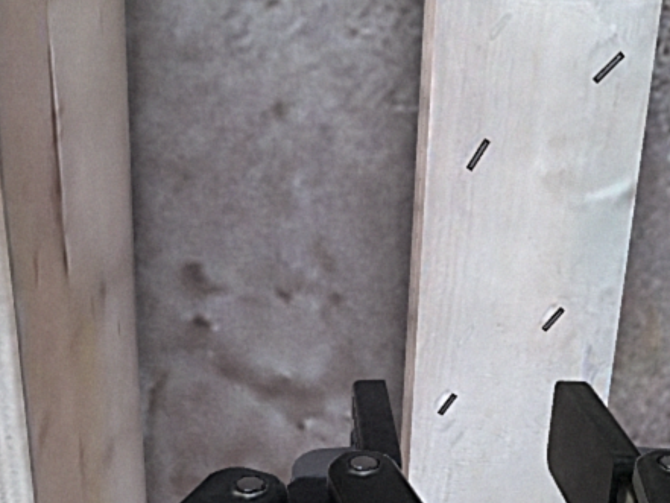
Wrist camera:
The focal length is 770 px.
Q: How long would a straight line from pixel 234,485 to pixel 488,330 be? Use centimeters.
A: 18.4 centimeters
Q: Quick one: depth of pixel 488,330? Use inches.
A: 11.2 inches
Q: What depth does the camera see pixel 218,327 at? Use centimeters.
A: 32.2 centimeters
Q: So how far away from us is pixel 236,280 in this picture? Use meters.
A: 0.317 meters
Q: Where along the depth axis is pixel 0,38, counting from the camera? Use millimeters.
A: 184 millimeters
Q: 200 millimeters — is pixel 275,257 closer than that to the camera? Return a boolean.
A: false
